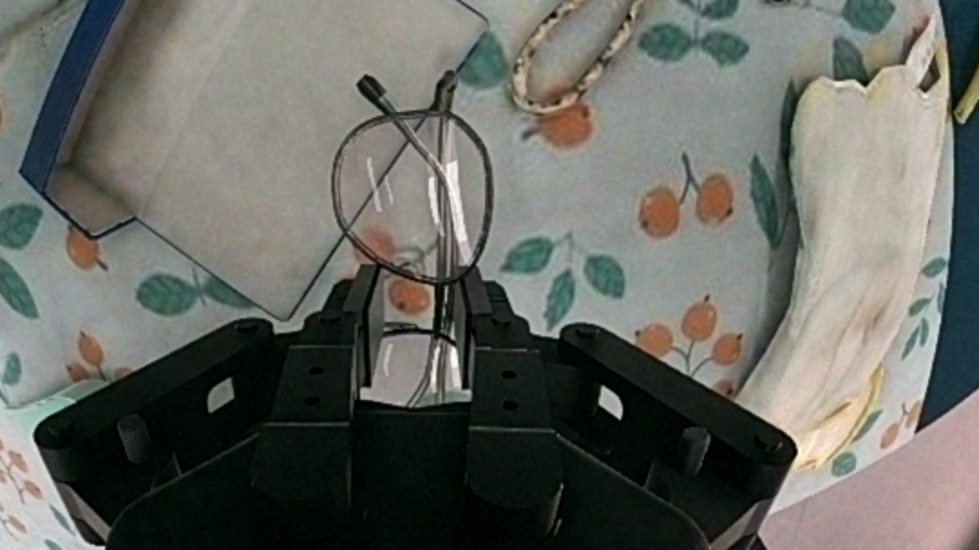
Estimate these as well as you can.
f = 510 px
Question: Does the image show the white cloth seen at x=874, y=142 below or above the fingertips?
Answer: In the image, the white cloth seen at x=874, y=142 is above the fingertips.

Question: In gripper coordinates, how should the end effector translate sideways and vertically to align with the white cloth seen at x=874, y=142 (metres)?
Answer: Go 0.220 m right and 0.058 m up.

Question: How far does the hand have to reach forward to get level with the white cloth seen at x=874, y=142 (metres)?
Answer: Looks like 0.044 m.

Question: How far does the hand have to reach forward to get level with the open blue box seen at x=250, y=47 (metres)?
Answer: Looks like 0.066 m.

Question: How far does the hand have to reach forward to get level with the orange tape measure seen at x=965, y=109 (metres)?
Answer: Looks like 0.044 m.

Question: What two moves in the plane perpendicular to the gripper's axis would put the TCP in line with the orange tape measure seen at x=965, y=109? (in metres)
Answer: The gripper should go 0.312 m right and 0.088 m up.

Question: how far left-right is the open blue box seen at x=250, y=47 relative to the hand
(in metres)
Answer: I'd say 0.071 m left.

